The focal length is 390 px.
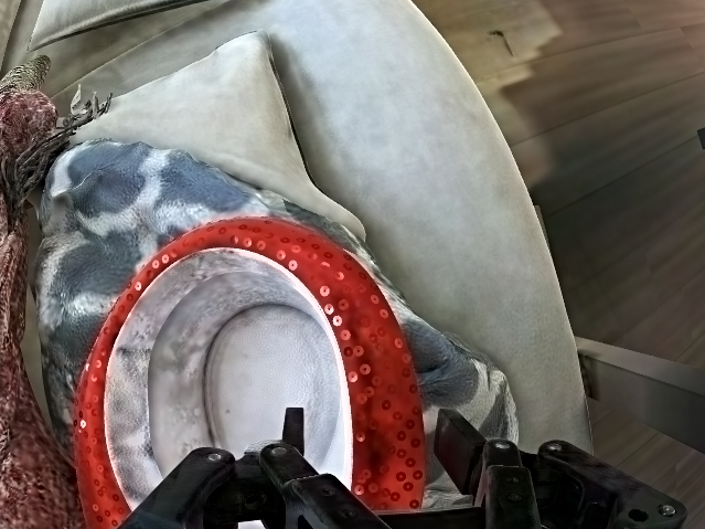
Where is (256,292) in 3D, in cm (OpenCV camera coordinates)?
(-6.2, 1.8, 24.9)

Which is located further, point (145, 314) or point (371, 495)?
point (145, 314)

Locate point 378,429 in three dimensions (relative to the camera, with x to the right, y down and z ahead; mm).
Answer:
(13, 73, 166)

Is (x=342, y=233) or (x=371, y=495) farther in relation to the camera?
(x=342, y=233)

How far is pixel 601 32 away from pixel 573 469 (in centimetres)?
135.1

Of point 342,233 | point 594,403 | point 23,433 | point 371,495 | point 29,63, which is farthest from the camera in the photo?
point 594,403

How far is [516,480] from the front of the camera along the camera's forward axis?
85 millimetres

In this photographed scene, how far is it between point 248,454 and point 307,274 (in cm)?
9.3

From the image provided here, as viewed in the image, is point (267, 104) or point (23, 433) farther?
point (267, 104)

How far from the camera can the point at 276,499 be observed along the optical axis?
99mm

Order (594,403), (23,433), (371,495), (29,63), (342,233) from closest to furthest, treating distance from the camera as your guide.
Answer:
1. (371,495)
2. (23,433)
3. (342,233)
4. (29,63)
5. (594,403)

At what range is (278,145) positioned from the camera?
0.368 meters

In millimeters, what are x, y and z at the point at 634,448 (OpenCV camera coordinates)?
(855, 528, 878)

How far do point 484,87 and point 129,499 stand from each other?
1.027 m

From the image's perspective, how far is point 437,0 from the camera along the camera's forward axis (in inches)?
35.07

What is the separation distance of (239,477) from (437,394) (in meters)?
0.215

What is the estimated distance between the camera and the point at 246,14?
1.495 ft

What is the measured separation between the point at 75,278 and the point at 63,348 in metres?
0.062

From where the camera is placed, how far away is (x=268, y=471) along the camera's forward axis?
0.095m

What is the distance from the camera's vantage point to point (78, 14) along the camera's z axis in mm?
385

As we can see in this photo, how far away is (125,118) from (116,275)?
16.3cm

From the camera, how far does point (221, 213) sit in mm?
291

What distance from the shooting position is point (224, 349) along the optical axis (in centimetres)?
26.5
